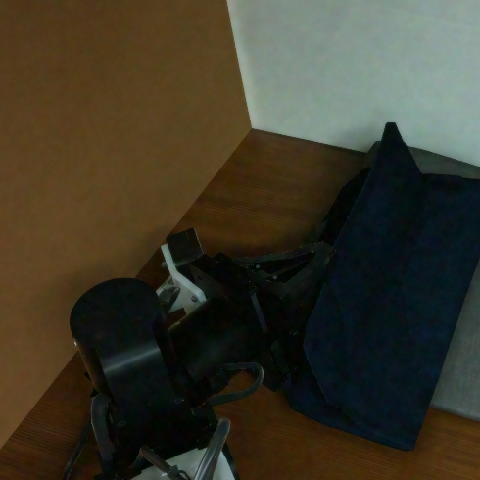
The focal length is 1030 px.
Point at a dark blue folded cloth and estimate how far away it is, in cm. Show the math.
Location: (377, 263)
Edge pixels: (327, 262), (461, 309)
Size in the image = √((461 - 327)² + (309 - 262)²) = 142 px
Physical size ≈ 11.5 cm
Distance = focal length · physical size / size in the image = 1030 · 11.5 / 142 = 83.4 cm
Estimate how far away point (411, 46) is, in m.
0.899
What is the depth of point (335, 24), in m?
0.918
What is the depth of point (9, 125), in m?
0.716
